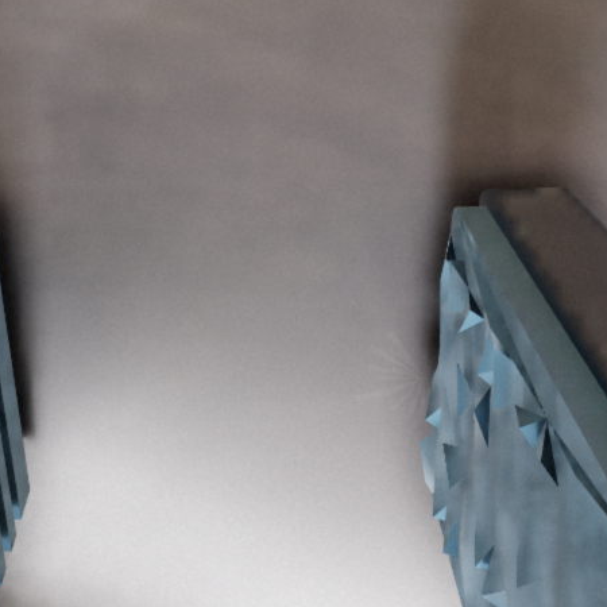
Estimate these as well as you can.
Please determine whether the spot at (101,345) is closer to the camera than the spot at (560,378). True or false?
False
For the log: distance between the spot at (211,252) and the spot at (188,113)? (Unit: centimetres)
Somewhere around 1.0 centimetres.
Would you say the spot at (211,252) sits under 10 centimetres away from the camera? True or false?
True
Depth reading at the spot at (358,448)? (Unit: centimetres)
It's roughly 8.5 centimetres from the lens.
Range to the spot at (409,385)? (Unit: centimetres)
The depth is 8.4 centimetres.
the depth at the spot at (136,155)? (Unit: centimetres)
Around 7.5 centimetres.
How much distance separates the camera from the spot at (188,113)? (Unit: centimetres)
I'd estimate 7.5 centimetres.
